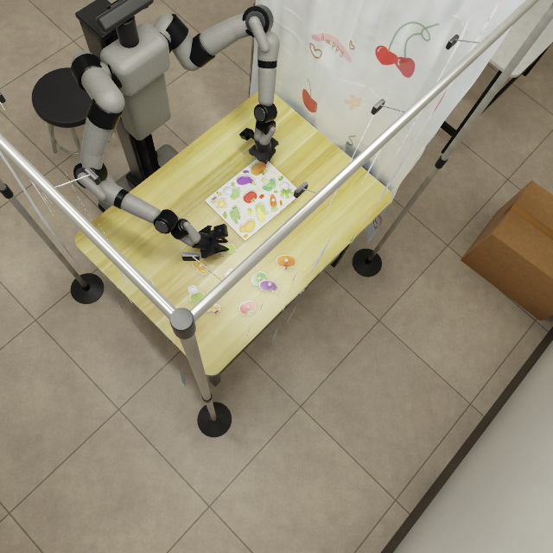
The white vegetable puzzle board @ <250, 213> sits 1.9 m from the camera.
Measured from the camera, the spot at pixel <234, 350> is 1.7 m away.
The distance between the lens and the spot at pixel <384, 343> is 2.6 m.
